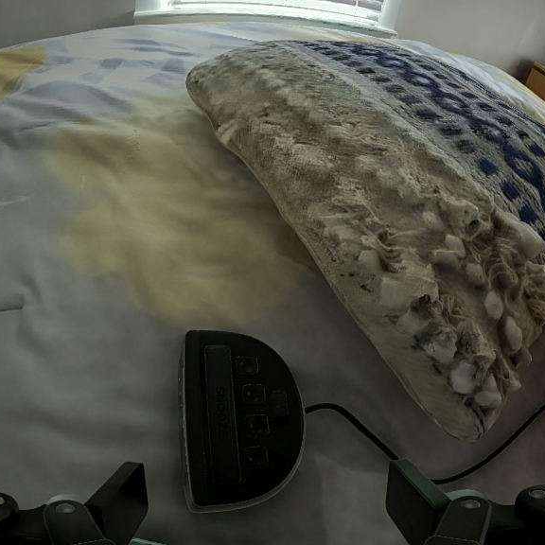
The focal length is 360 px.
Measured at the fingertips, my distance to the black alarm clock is 0.050m.
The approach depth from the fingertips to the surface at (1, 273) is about 0.112m.
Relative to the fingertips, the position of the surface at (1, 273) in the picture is higher.
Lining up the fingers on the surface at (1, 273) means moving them 0.220m left and 0.091m up.
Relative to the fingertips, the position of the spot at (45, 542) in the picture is lower.
